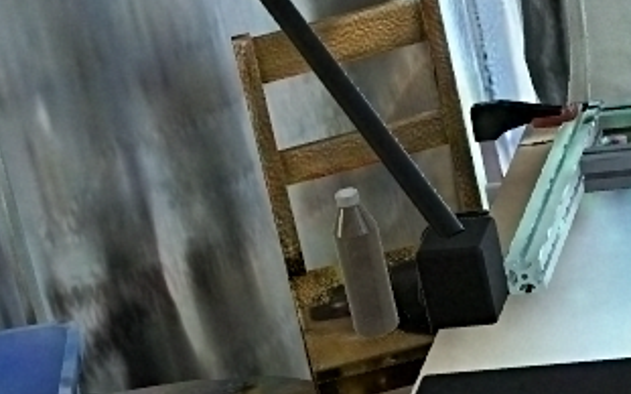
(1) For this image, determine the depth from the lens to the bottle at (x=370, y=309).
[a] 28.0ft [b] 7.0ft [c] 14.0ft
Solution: [c] 14.0ft
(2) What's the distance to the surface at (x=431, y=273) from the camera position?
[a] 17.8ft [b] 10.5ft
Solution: [b] 10.5ft
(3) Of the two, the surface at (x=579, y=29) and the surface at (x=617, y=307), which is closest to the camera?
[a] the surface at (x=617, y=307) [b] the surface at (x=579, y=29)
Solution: [a] the surface at (x=617, y=307)
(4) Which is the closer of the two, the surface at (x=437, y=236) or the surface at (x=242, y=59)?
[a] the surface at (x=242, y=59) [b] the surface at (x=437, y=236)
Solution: [b] the surface at (x=437, y=236)
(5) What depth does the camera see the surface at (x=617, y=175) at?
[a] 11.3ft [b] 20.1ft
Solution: [a] 11.3ft
